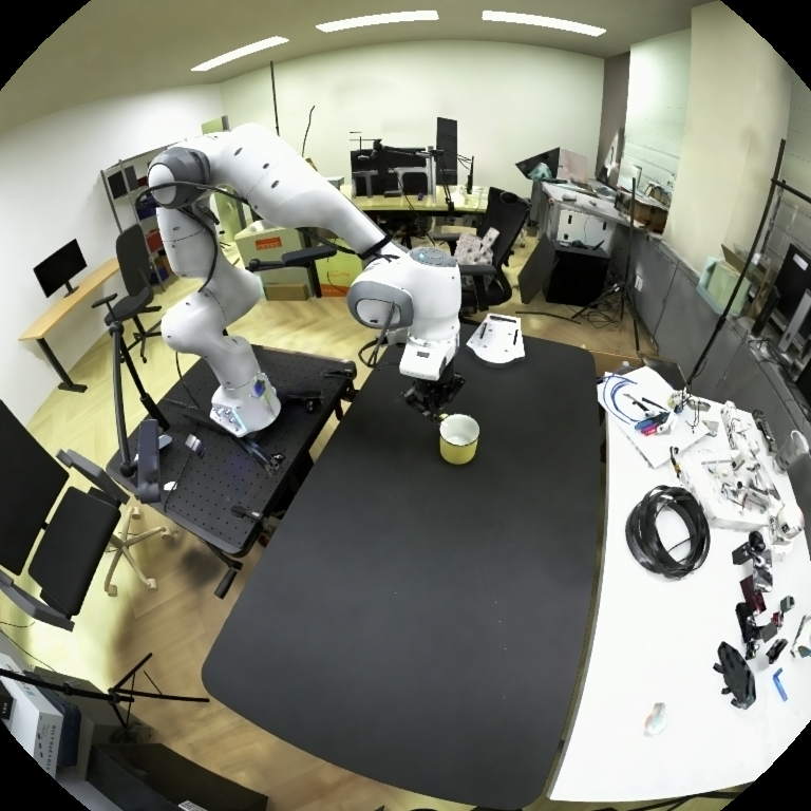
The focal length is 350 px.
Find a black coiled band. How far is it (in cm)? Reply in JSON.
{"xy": [654, 540], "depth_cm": 58.6}
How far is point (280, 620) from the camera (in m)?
0.58
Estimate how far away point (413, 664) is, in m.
0.52
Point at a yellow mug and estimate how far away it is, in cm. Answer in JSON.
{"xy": [466, 434], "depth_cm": 86.1}
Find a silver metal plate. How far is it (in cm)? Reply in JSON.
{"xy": [489, 354], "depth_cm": 108.3}
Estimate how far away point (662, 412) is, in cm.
89.8
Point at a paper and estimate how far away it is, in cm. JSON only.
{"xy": [660, 390], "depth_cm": 97.3}
